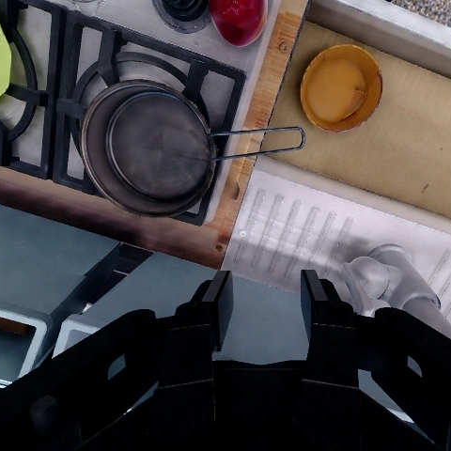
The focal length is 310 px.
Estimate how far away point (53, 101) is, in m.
0.245
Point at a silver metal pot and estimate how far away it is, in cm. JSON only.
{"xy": [145, 176], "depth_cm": 25.5}
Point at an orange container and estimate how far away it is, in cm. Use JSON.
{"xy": [342, 71], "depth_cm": 33.2}
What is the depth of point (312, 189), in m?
0.288
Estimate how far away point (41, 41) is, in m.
0.239
